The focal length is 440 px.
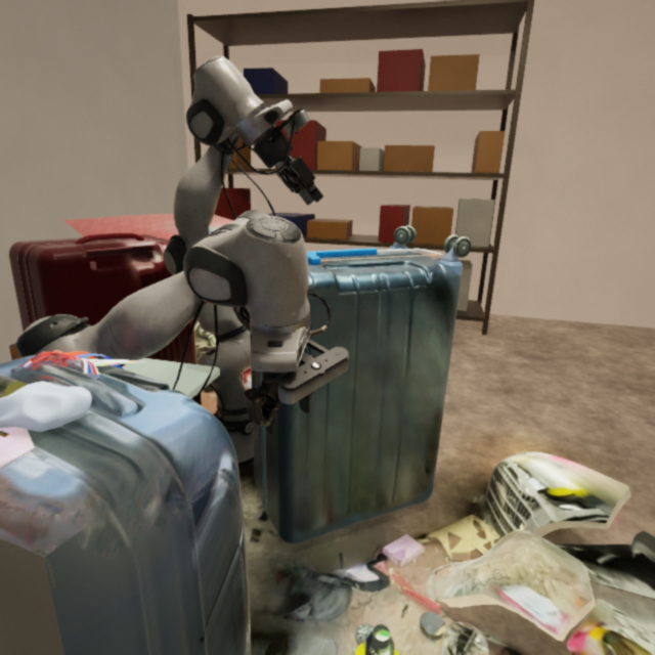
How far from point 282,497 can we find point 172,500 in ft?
2.292

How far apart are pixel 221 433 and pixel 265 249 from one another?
0.739 ft

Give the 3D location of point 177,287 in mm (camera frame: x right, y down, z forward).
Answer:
(-258, -69, 756)

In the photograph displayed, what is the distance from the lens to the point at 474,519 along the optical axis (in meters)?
1.215

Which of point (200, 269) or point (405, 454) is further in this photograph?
point (405, 454)

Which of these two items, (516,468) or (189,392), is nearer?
(189,392)

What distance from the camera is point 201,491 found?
436mm

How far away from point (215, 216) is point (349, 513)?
61.90 inches

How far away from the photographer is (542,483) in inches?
40.16

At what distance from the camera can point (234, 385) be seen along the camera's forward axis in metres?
1.324

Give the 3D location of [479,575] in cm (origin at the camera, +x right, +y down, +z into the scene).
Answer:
(31.2, 51.0, 90.4)

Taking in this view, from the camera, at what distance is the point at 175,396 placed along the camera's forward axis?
0.522m

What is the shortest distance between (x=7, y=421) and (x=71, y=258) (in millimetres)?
887

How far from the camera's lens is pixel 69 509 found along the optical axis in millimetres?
346

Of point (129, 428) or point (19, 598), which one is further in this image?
point (129, 428)

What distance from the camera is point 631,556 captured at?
959mm

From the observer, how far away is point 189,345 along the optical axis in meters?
1.520
